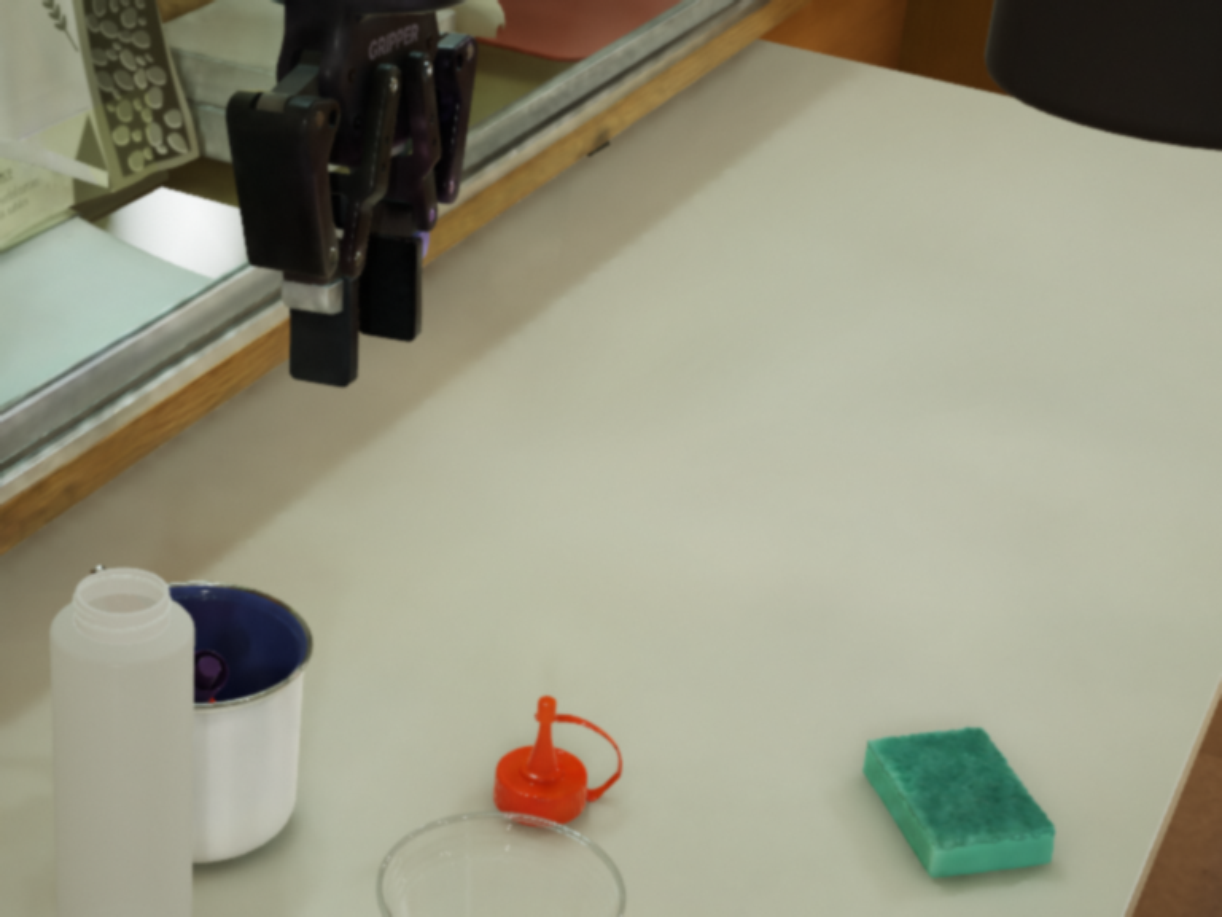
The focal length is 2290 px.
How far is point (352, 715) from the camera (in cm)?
108.5
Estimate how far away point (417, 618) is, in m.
1.165
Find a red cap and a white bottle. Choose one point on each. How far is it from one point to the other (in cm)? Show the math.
Red cap: pixel (546, 790), depth ≈ 102.0 cm
White bottle: pixel (97, 642), depth ≈ 84.1 cm
Difference across the image ≈ 17.9 cm
Depth difference = 102.0 − 84.1 = 17.9 cm
Straight-line distance = √(difference across the image² + depth difference²) = √(17.9² + 17.9²) = 25.3 cm
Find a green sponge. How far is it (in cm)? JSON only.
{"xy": [960, 835], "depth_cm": 101.6}
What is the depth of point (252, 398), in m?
1.361
